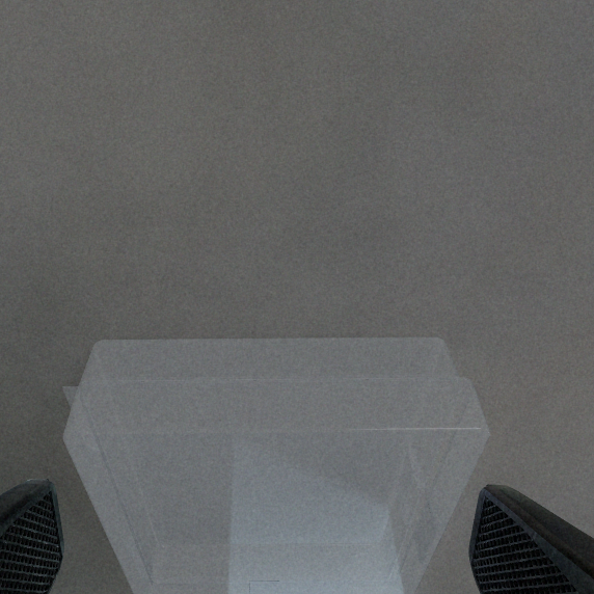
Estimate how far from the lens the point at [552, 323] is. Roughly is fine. 13 cm
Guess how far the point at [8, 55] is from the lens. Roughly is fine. 9 cm
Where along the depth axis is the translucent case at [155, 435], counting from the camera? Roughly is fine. 10 cm
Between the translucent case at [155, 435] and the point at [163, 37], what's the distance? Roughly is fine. 7 cm
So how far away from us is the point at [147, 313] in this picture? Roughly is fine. 13 cm
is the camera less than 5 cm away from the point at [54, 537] No
